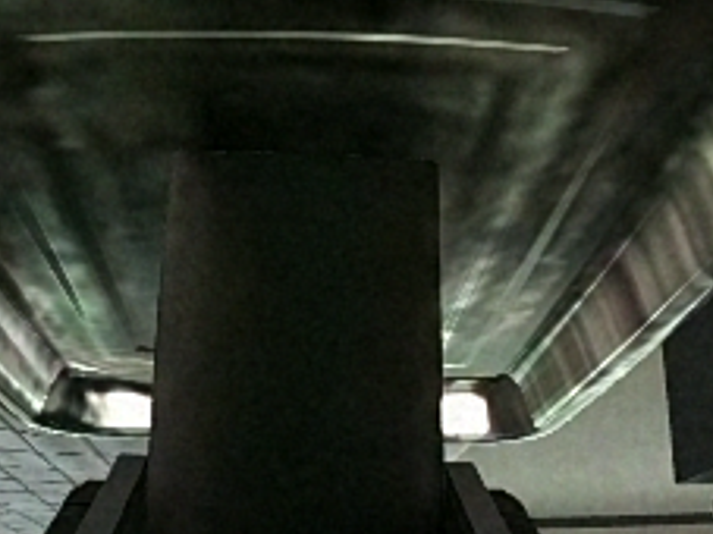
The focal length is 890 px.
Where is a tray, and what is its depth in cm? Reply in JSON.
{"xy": [522, 67], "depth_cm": 14.1}
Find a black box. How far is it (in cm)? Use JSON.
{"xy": [290, 425], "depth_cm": 14.0}
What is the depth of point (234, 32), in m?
0.133
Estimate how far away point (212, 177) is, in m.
0.154
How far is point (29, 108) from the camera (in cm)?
15.1
